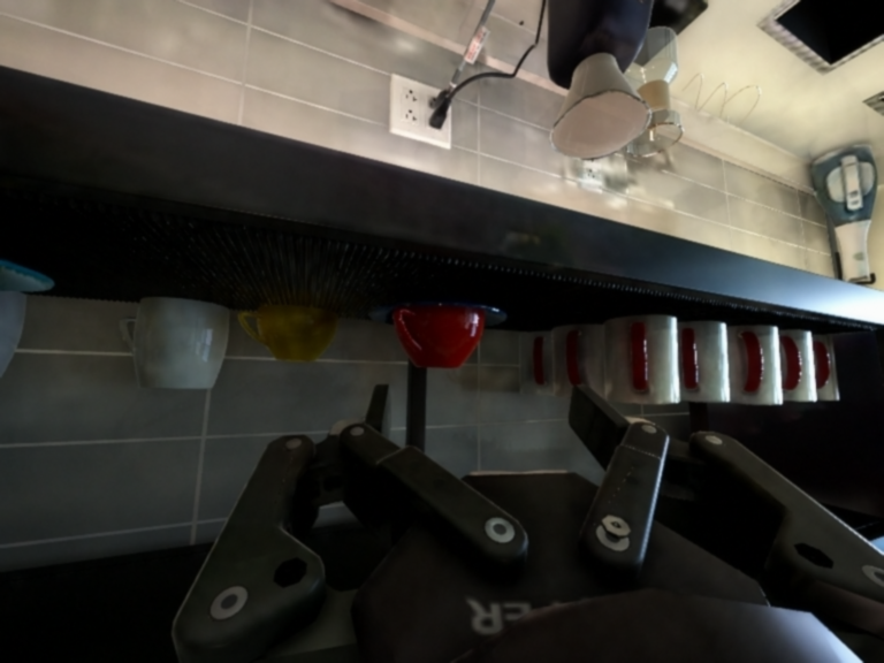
the yellow cup @ <291, 341> span across: 2.6 inches
foreground pick, the coffee grinder @ <587, 36> vs the handheld vacuum @ <855, 190>: the coffee grinder
farther item, the grinder hopper vs the yellow cup @ <291, 341>: the grinder hopper
